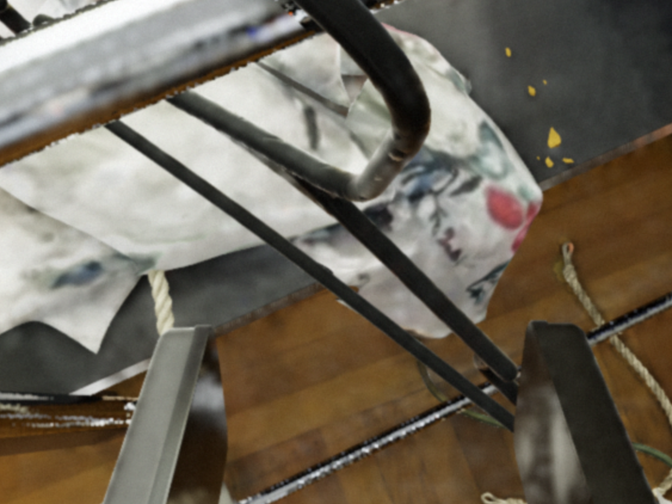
If you measured from the camera, would the rope at (x=669, y=411) or the cord at (x=165, y=321) be closer?
the cord
What's the distance to point (x=591, y=130) from the camera position?
0.554 m
closer to camera: point (x=358, y=234) or the black hanger at (x=318, y=0)?
the black hanger at (x=318, y=0)
Depth reading at point (x=259, y=324)?
0.985 m
what depth is point (x=442, y=268) at
0.541 m
Work out which of point (x=63, y=237) and point (x=657, y=246) is closer to the camera.
point (x=63, y=237)
